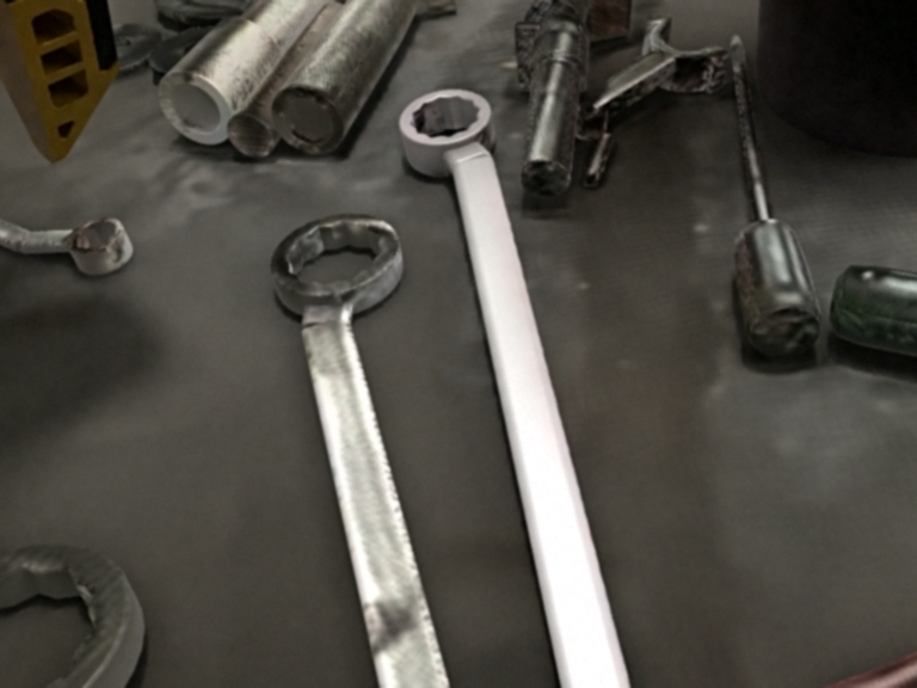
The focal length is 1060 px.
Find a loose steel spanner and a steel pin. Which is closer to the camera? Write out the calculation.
Loose steel spanner: at (367, 486), depth ≈ 28.9 cm
Steel pin: at (359, 24), depth ≈ 43.6 cm
Compare the depths: 28.9 < 43.6
Closer to the camera: loose steel spanner
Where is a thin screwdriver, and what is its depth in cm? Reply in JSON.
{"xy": [774, 323], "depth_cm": 30.1}
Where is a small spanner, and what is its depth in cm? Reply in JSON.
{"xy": [104, 238], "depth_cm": 38.8}
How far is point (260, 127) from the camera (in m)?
0.411
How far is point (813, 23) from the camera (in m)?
0.363
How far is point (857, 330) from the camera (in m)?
0.301
